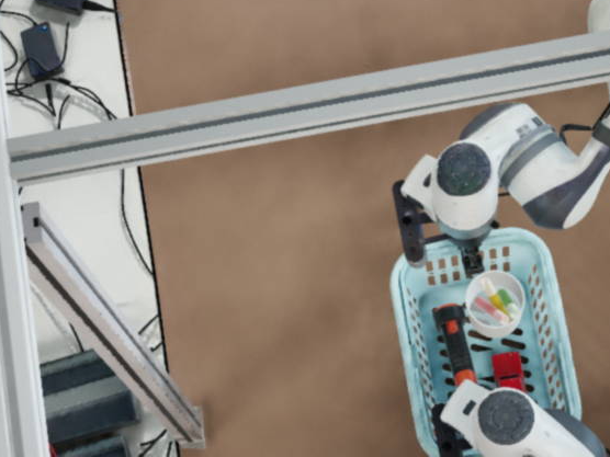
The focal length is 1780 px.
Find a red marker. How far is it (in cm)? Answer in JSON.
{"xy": [481, 301], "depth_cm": 268.5}
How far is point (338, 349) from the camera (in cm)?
274.6
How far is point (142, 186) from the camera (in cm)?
286.6
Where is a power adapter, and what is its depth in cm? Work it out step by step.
Position in the image: (40, 49)
Opposite edges: (25, 52), (57, 43)
Size in pixels = sqrt((57 - 25)^2 + (52 - 43)^2) = 33 px
Actual size ≈ 5.4 cm
Depth = focal length * actual size / size in pixels = 1780 * 5.4 / 33 = 291.3 cm
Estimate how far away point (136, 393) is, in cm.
229.7
